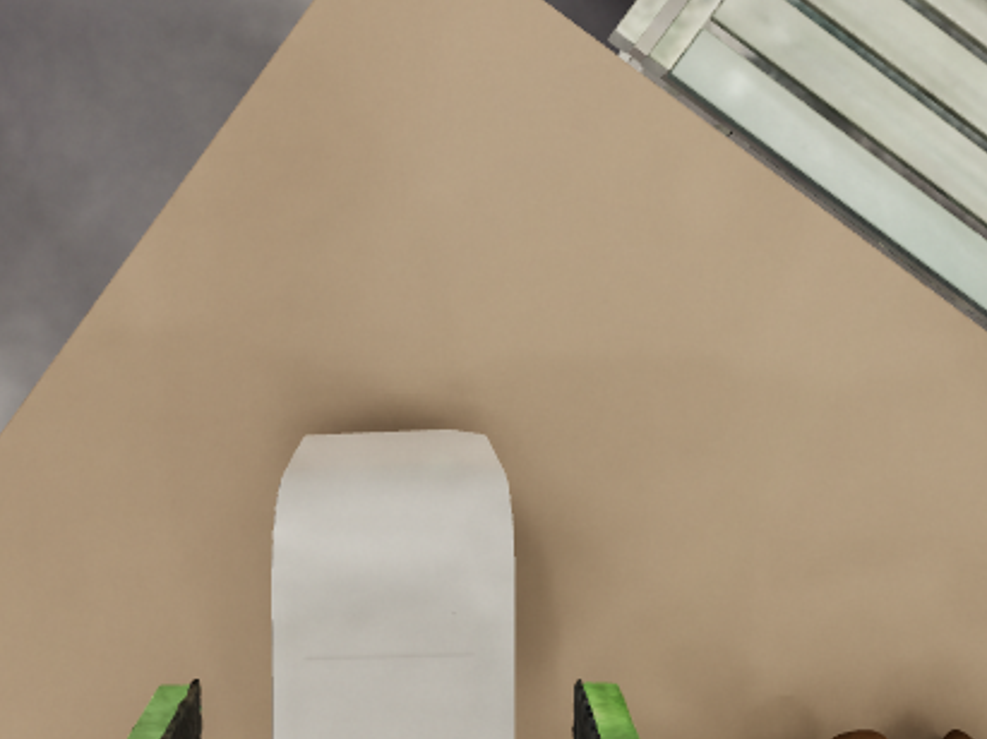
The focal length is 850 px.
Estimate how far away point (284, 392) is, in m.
0.23
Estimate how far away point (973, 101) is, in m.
0.37
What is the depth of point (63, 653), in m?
0.23
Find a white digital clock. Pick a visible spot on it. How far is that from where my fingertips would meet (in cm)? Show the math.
Where the fingertips would meet: pixel (391, 700), depth: about 18.5 cm
White digital clock: pixel (397, 632), depth: about 16.1 cm
Forward = object depth - fingertip depth = 16.1 - 18.5 = -2.4 cm
Right of the fingertips: about 0.3 cm
Down from the fingertips: about -2.5 cm
Straight-line distance = sqrt(forward^2 + right^2 + down^2) = sqrt((-2.4)^2 + 0.3^2 + (-2.5)^2) = 3.5 cm
